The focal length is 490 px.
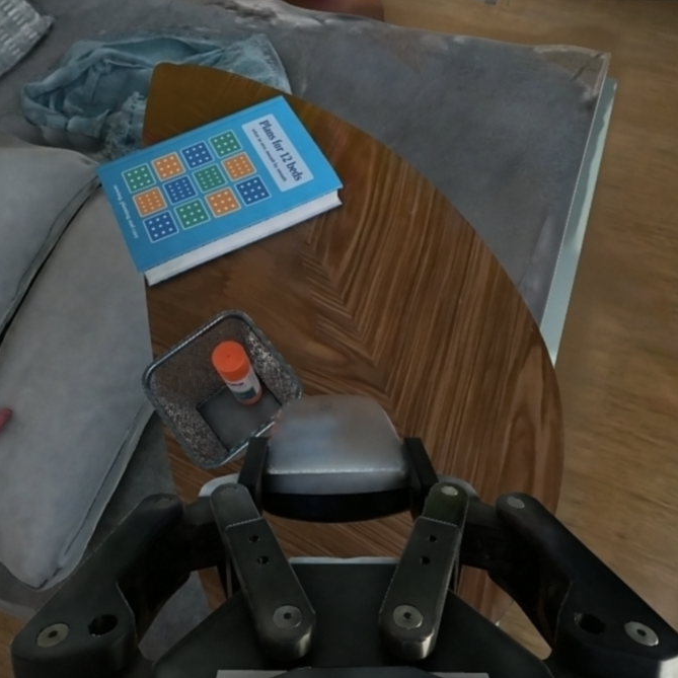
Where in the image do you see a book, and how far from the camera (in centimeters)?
(206, 198), 52.6 centimeters

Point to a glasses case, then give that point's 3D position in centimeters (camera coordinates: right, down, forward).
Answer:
[356,478], at (0.6, 4.9, 17.3)

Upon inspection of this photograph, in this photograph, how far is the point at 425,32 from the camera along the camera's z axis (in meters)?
1.314

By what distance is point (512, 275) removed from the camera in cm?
105.6

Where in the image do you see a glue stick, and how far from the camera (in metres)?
[247, 392], 0.444 metres

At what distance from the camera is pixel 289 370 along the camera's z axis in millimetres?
379

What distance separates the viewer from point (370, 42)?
4.178 ft

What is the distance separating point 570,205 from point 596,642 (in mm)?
1224

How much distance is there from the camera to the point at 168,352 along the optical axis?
383mm

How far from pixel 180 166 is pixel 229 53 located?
2.798 ft

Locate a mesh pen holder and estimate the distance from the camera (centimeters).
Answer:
(225,426), 47.1 centimeters

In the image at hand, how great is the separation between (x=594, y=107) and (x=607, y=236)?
1.730 ft

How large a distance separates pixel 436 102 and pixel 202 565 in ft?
4.137

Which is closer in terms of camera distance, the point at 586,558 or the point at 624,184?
the point at 586,558

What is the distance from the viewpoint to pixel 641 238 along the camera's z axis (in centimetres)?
162.7

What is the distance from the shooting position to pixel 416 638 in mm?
99

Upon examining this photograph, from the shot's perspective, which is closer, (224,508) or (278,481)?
(224,508)

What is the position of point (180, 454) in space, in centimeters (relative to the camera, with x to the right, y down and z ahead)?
(-15.0, 10.9, 46.3)

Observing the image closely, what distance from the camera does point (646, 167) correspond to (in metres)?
1.717

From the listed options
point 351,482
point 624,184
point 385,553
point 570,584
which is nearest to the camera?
point 570,584

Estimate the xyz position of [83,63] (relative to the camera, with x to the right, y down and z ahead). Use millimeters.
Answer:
(-660, -711, 1237)
